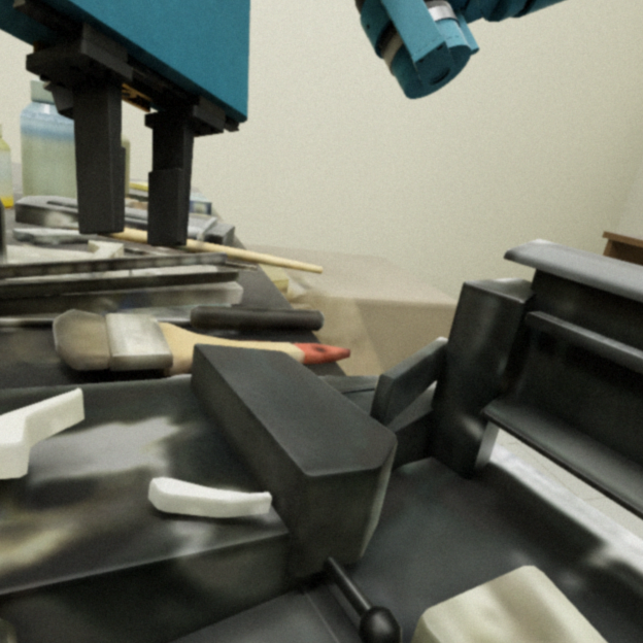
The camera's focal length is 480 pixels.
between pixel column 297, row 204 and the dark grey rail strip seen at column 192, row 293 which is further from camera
pixel column 297, row 204

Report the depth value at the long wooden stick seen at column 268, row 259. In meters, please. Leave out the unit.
0.551

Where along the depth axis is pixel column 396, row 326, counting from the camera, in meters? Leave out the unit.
1.238

